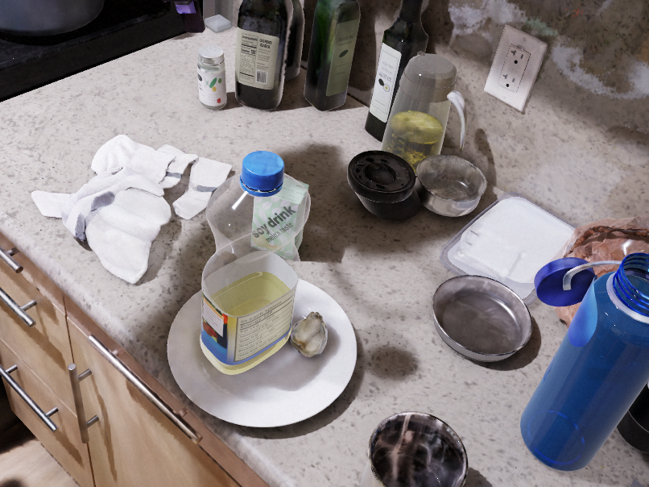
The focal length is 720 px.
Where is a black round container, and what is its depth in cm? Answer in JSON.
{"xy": [384, 177], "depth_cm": 107.3}
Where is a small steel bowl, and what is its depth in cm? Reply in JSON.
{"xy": [455, 192], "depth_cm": 115.3}
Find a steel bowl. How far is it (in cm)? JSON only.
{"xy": [485, 326], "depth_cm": 95.6}
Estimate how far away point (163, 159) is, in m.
1.057
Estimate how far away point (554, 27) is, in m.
0.992
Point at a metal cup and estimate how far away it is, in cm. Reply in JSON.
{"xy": [408, 468], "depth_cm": 78.8}
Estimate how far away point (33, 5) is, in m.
1.144
